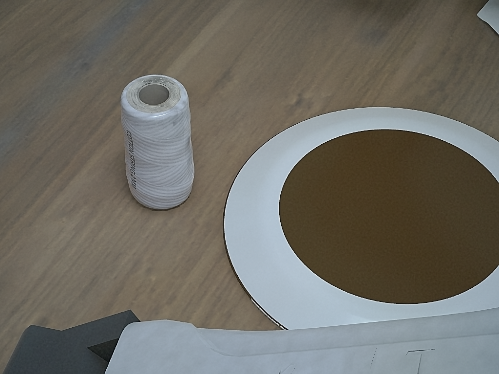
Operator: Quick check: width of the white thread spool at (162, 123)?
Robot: around 4.9cm
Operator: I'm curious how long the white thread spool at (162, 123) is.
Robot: around 10.7cm
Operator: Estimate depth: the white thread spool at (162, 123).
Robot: around 77.3cm
